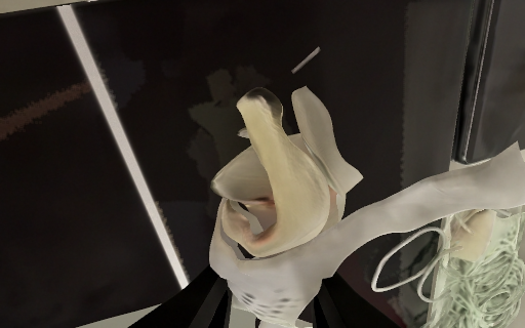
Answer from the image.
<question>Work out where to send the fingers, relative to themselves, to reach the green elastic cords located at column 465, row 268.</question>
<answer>150 millimeters right; 83 millimeters down; 91 millimeters forward</answer>
